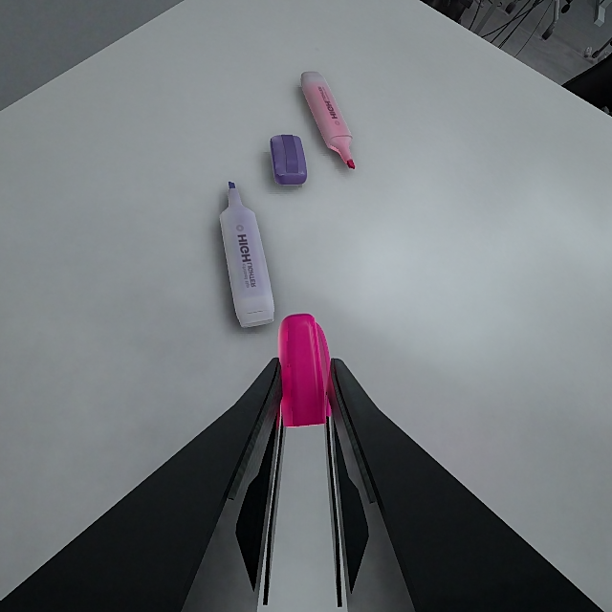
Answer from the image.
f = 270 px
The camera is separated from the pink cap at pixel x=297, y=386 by 8.4 centimetres.
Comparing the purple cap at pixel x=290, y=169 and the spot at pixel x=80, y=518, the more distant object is the purple cap at pixel x=290, y=169.
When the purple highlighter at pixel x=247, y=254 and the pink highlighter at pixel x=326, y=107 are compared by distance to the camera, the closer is the purple highlighter.
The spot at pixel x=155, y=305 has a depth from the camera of 16.3 centimetres.
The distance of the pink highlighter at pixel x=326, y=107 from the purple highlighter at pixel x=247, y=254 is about 16.3 centimetres.
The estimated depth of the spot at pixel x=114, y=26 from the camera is 58.4 centimetres.
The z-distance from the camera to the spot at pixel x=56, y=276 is 15.7 centimetres.
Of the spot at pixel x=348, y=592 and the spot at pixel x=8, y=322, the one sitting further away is the spot at pixel x=8, y=322.
